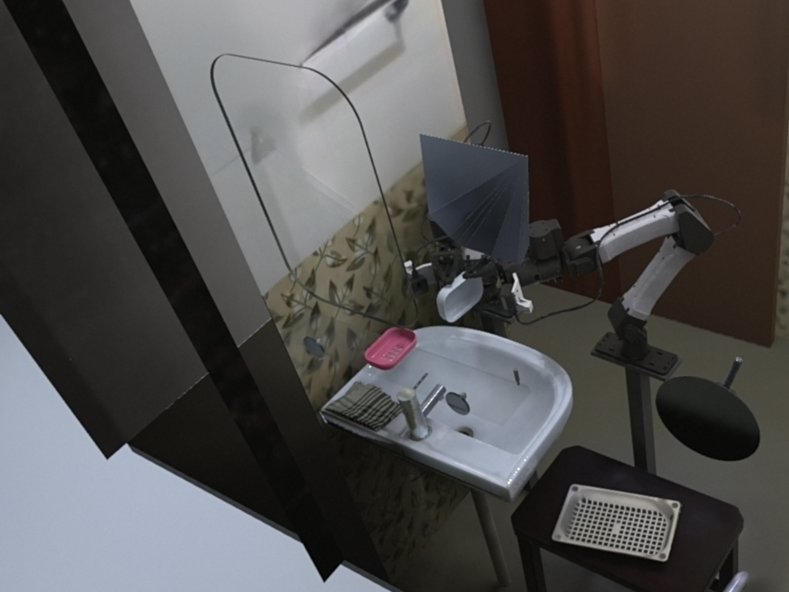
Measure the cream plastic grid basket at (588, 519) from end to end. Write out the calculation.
True span: about 27.6 cm
Opposite edges: (561, 511), (674, 532)
Span in the image = sqrt((674 - 561)^2 + (532 - 511)^2) = 115 px
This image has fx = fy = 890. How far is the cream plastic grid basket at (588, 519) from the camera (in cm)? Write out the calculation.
Distance = focal length * true span / span in the image = 890 * 27.6 / 115 = 213.6 cm
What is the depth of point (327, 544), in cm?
275.3
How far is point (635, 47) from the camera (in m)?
2.72
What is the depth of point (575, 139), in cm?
308.4
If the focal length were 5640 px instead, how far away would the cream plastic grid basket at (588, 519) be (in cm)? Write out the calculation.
Distance = focal length * true span / span in the image = 5640 * 27.6 / 115 = 1353.6 cm
